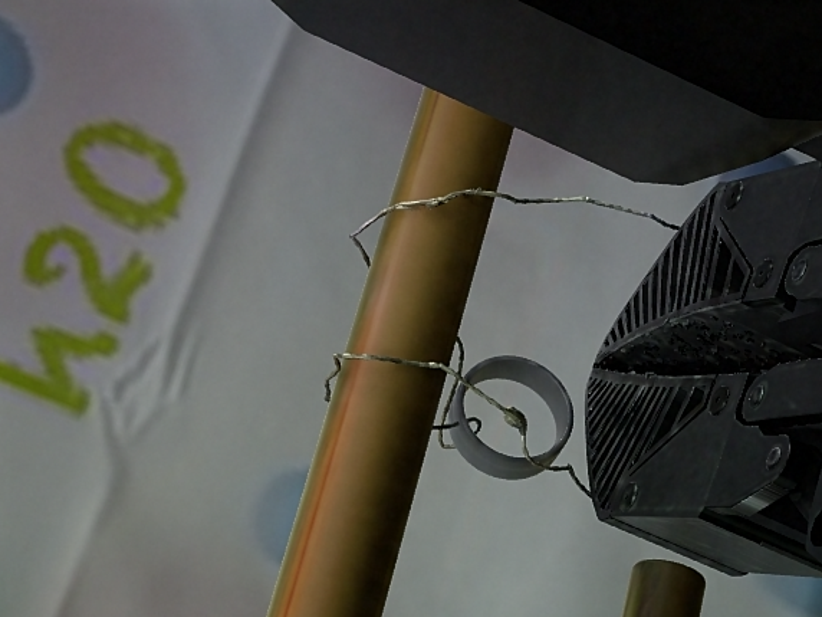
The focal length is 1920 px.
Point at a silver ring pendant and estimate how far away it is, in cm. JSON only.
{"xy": [496, 466], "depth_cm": 34.5}
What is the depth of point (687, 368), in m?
0.348
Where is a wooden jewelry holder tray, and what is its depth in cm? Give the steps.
Position in the image: (352, 471)
Edges: (278, 575), (385, 603)
Span in pixels = √((385 - 278)² + (603 - 575)²) = 111 px
Physical span ≈ 1.8 cm
Distance from the camera = focal length · physical span / span in pixels = 1920 · 1.8 / 111 = 31.1 cm
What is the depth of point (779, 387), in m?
0.282
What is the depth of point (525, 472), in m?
0.347
